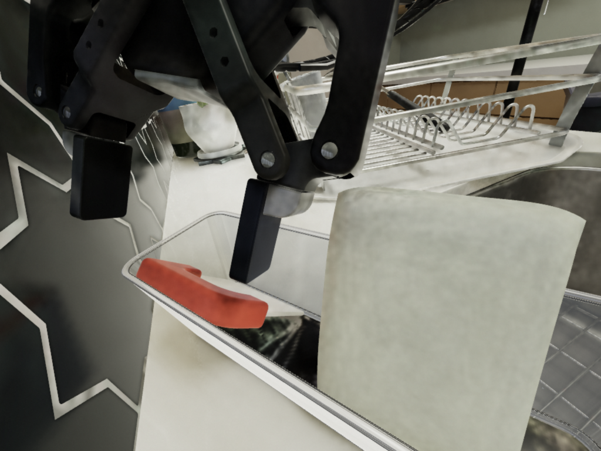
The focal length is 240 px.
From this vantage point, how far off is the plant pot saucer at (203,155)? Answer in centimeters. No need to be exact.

54

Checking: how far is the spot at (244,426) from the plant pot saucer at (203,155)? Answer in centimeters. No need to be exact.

53

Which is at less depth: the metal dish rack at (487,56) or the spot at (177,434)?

spot at (177,434)

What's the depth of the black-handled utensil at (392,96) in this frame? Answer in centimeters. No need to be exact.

43

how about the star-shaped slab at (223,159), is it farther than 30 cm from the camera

yes

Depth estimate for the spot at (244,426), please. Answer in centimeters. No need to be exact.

12

